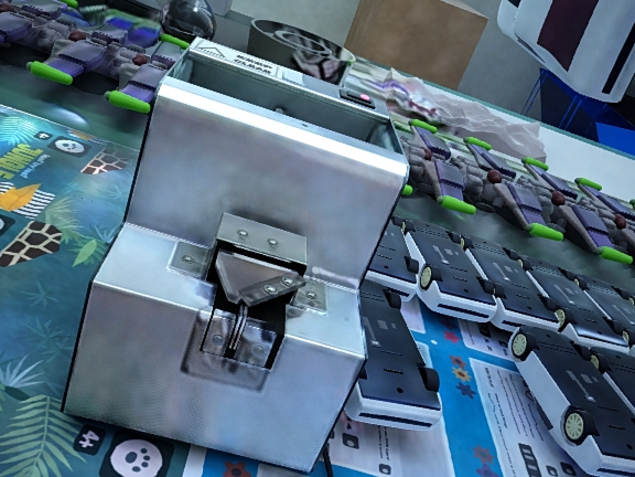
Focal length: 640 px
I'm trying to tell which is farther from the camera, the surface at (222, 425) or the surface at (423, 128).
Answer: the surface at (423, 128)
What's the spatial distance between the silver screw feeder machine at (245, 309) and the surface at (461, 205), in inches?
Answer: about 17.2 inches
Which of the surface at (461, 205) and the surface at (232, 400) is at the greater distance from the camera?
Answer: the surface at (461, 205)
Let me check the distance from the surface at (329, 374) to the surface at (222, 425). Measure in inches.
Answer: about 2.3 inches
